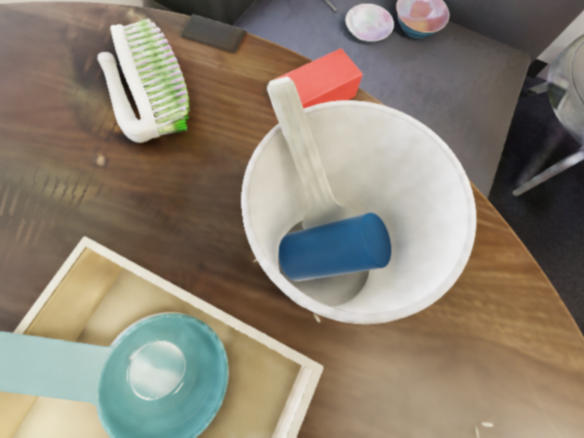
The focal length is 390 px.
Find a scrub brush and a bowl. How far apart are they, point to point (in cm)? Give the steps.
Scrub brush: pixel (176, 108), depth ≈ 27.8 cm
Bowl: pixel (380, 23), depth ≈ 129.0 cm
Gap in the image plane ≈ 58.7 cm
Depth gap = 129.0 - 27.8 = 101.2 cm
Straight-line distance = √(gap in the image plane² + depth gap²) = √(58.7² + 101.2²) = 117.0 cm
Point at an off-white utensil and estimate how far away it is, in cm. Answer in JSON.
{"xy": [293, 124], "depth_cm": 14.7}
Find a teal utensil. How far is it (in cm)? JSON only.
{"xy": [139, 387], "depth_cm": 20.4}
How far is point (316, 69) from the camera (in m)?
0.284
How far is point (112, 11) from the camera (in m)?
0.335
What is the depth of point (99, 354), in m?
0.175
